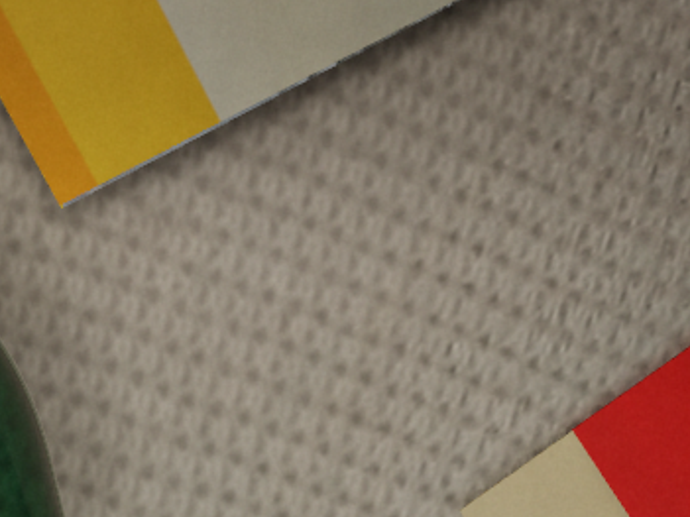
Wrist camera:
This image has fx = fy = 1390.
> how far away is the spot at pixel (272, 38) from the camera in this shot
~0.360 m
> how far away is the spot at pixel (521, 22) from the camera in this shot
~0.375 m
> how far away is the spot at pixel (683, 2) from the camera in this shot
~0.379 m
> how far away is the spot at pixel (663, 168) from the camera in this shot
~0.384 m
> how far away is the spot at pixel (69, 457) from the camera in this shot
~0.377 m
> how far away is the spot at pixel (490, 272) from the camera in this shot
~0.383 m
